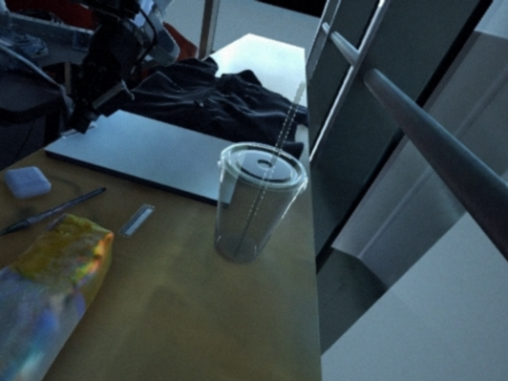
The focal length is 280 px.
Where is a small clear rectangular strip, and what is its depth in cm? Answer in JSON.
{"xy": [144, 211], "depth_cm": 37.9}
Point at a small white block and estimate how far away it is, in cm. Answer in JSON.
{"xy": [31, 183], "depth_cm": 35.1}
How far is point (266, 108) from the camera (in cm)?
74.9
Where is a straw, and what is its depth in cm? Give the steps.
Location: (288, 120)
Edges: (270, 167), (304, 81)
Size in the image = √((304 - 270)² + (167 - 81)²) = 92 px
Actual size ≈ 8.7 cm
Depth = focal length · actual size / size in the image = 280 · 8.7 / 92 = 26.5 cm
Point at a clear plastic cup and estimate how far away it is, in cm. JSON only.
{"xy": [243, 235], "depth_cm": 30.4}
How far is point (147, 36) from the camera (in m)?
0.44
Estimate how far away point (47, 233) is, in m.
0.25
